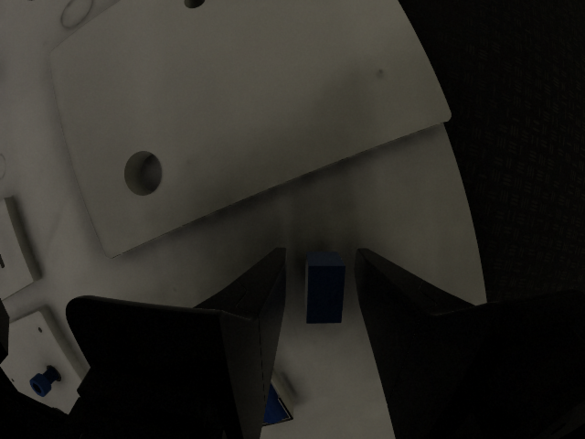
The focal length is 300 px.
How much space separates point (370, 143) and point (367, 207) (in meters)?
0.028

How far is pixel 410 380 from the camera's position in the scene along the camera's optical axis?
0.202ft

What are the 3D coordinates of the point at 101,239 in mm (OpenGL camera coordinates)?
(-79, -8, -106)

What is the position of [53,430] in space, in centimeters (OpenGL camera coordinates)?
(-4.6, -4.0, -3.3)

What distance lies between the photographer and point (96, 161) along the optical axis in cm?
10.1

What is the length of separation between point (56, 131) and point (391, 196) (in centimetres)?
16.3

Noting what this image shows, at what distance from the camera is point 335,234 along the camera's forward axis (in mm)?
119

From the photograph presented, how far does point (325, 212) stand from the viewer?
118 mm

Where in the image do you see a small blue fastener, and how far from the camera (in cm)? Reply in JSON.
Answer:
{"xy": [39, 388], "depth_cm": 10.6}

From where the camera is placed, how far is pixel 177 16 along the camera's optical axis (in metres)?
0.092

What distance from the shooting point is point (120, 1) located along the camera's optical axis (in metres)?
0.089

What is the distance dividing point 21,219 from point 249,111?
143 mm

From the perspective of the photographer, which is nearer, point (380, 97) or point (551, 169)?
point (380, 97)

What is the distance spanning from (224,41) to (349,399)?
172 millimetres

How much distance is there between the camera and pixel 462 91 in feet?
0.378

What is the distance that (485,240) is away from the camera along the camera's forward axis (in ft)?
0.414

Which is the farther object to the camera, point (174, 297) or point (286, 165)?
point (174, 297)
